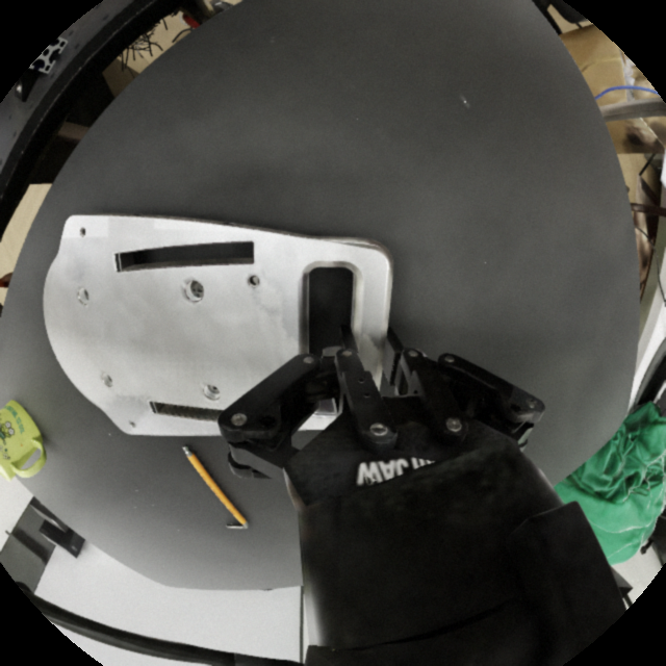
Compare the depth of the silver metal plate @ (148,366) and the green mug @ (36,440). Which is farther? The green mug
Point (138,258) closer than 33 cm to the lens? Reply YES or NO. YES
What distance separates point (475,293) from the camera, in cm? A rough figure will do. Around 18 cm
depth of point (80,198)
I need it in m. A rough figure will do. Around 0.13 m
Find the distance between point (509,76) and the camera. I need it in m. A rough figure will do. Around 0.11 m
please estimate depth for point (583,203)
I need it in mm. Around 149 mm
